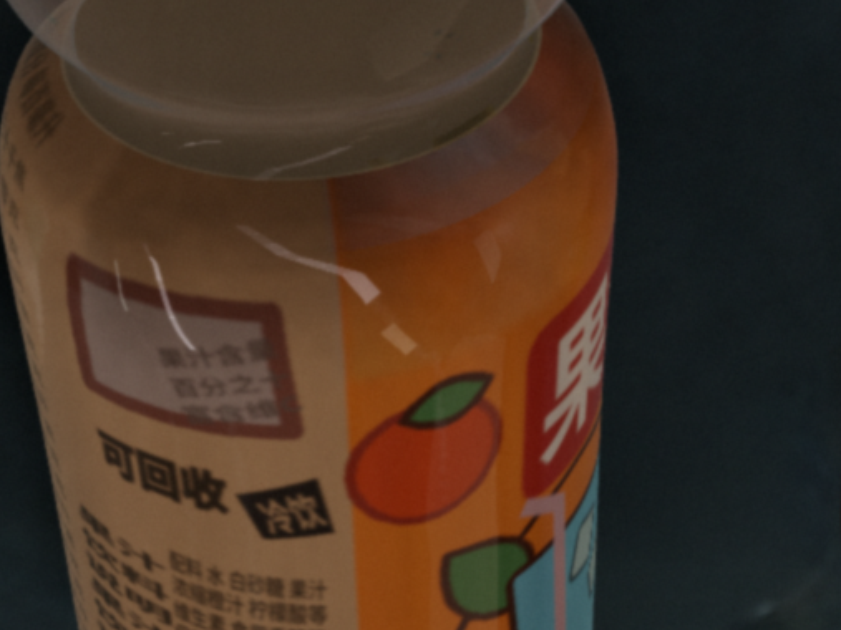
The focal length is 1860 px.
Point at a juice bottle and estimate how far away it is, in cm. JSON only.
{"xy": [243, 17], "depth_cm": 14.2}
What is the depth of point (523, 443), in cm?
17.7
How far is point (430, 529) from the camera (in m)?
0.176
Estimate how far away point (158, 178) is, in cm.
16.1
